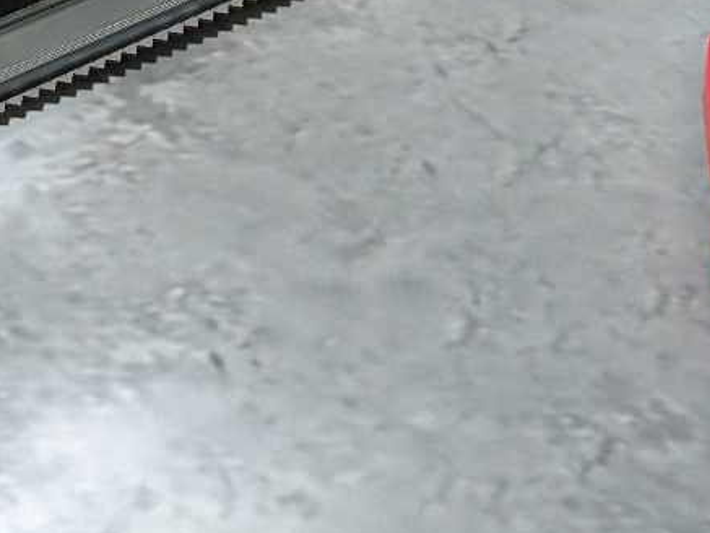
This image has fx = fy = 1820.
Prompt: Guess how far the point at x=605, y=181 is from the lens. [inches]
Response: Approximately 12.2 in

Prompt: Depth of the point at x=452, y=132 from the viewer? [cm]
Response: Approximately 31.6 cm

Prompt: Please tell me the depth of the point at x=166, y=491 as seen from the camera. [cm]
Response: Approximately 25.1 cm

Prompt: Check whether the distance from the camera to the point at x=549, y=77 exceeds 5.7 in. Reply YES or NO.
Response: YES

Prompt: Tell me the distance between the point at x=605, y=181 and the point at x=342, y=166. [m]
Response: Approximately 0.045 m

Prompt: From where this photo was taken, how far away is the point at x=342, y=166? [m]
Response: Approximately 0.306 m

